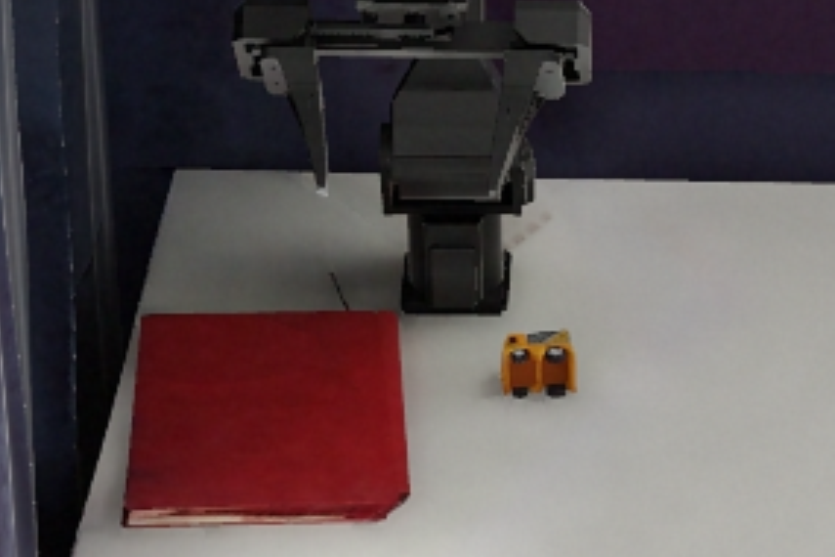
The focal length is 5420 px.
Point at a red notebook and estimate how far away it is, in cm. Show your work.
Pixel: (309, 400)
Edge pixels: (132, 410), (404, 404)
Span in pixels = sqrt((404 - 132)**2 + (410 - 404)**2) = 272 px
Actual span ~ 15.9 cm
Depth = focal length * actual span / span in pixels = 5420 * 15.9 / 272 = 316.8 cm
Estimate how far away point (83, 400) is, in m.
3.399
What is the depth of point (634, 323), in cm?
324.8
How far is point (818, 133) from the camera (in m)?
3.407
